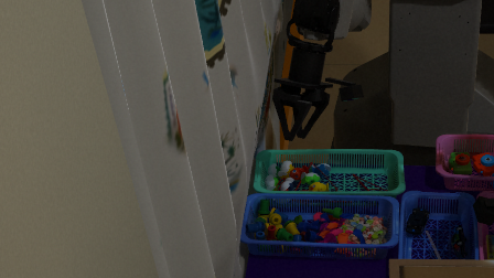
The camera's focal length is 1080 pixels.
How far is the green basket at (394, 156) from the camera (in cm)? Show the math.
Real span ≈ 27.9 cm
Edge pixels: (254, 168), (404, 174)
Span in pixels = √((404 - 254)² + (174 - 168)²) = 150 px
Depth = focal length × real span / span in pixels = 1080 × 27.9 / 150 = 200.9 cm
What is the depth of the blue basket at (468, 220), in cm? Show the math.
Real span ≈ 13.5 cm
Edge pixels: (399, 224), (477, 226)
Span in pixels = √((477 - 399)² + (226 - 224)²) = 78 px
Depth = focal length × real span / span in pixels = 1080 × 13.5 / 78 = 186.9 cm
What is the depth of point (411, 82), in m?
2.317
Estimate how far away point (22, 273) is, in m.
0.994
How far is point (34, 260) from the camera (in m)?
1.028
